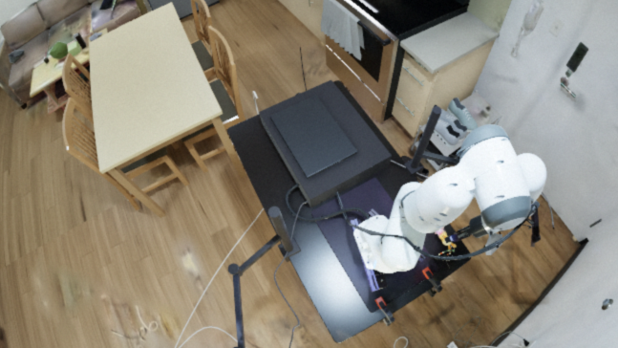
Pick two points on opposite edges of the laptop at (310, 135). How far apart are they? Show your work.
Actual size ≈ 22.6 cm
Opposite edges: (289, 149), (335, 121)
Size in the image = √((335 − 289)² + (149 − 121)²) = 54 px
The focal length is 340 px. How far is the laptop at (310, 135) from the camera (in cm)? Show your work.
Distance = focal length × actual size / size in the image = 340 × 22.6 / 54 = 142.3 cm
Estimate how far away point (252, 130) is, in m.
1.534
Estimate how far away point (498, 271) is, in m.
1.806
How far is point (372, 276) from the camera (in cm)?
109.3
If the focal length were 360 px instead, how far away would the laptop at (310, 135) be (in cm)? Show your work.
Distance = focal length × actual size / size in the image = 360 × 22.6 / 54 = 150.7 cm
